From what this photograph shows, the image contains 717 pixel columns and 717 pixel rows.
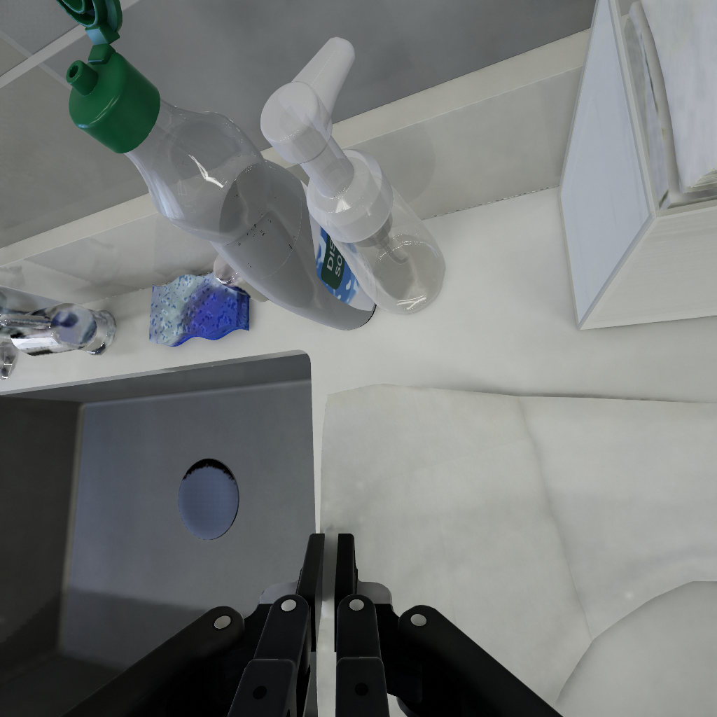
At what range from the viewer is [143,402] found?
63.6 cm

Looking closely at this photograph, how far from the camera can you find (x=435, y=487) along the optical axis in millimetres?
214

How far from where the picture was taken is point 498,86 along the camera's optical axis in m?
0.202

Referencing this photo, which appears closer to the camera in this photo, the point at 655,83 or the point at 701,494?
the point at 655,83

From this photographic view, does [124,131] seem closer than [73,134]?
Yes

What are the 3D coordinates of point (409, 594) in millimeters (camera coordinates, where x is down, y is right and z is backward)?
(121, 26, -195)

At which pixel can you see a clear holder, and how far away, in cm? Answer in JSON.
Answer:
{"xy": [615, 273], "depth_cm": 16.4}

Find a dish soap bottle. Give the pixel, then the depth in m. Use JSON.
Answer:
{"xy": [202, 195], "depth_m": 0.158}

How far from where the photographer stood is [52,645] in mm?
611

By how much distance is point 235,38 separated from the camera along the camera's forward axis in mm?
185

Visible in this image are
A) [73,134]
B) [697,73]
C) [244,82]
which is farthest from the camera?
[73,134]

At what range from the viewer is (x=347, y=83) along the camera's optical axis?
212 millimetres

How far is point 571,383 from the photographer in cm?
25.7

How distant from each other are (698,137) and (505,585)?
22.6 centimetres

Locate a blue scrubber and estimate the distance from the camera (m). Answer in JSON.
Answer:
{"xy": [214, 316], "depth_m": 0.362}

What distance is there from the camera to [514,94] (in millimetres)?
201

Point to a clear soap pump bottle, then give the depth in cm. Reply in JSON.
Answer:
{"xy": [408, 248], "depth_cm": 22.9}

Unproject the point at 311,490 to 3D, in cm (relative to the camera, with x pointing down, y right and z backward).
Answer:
(17.2, -6.1, -49.6)

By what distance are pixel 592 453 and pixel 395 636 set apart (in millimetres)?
190

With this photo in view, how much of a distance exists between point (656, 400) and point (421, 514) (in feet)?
0.544

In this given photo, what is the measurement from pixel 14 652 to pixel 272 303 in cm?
68.4
